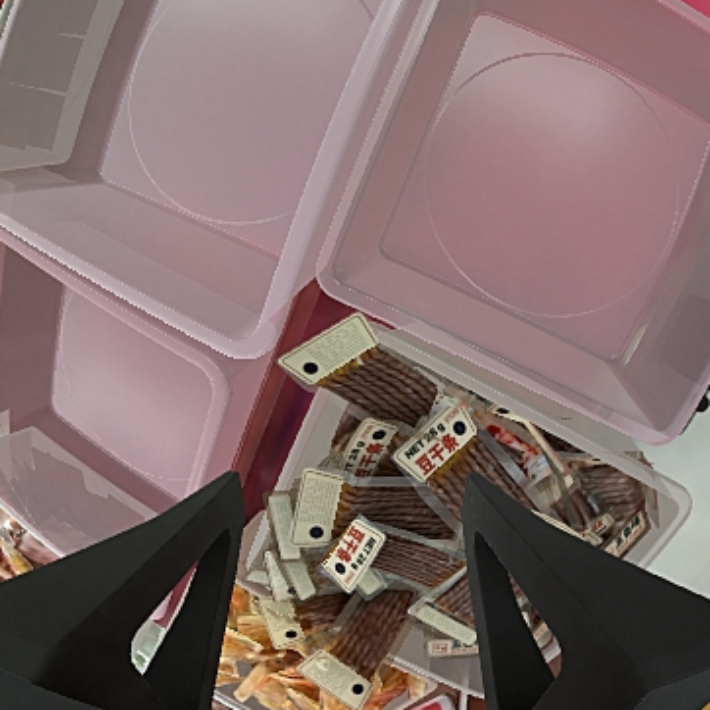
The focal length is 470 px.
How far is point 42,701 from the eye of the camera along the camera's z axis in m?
0.031

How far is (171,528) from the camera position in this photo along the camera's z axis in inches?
2.89

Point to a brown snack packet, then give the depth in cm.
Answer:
[375, 385], 33.5 cm

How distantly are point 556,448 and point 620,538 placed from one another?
101mm

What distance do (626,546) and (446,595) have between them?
0.159 metres

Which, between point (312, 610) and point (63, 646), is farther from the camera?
point (312, 610)

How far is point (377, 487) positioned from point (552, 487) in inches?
5.66

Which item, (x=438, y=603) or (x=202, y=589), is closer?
(x=202, y=589)

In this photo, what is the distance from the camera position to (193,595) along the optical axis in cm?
9.0

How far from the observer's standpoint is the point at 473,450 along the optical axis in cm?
34.6

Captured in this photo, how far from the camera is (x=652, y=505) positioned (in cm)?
31.1

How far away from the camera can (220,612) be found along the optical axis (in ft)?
0.297

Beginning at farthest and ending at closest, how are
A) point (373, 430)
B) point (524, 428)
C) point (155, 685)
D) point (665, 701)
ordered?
point (524, 428)
point (373, 430)
point (155, 685)
point (665, 701)

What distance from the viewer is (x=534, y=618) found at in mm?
371

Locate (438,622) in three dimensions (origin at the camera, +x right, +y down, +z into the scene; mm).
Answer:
(77, 249, 379)

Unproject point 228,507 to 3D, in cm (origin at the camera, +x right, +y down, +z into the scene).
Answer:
(-2.9, 3.5, 10.0)

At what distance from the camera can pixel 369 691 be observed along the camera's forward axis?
339 mm

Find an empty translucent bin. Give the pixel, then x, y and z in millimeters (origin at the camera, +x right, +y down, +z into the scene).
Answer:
(204,20), at (-132, -292, 319)

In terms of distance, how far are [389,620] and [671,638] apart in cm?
41.6
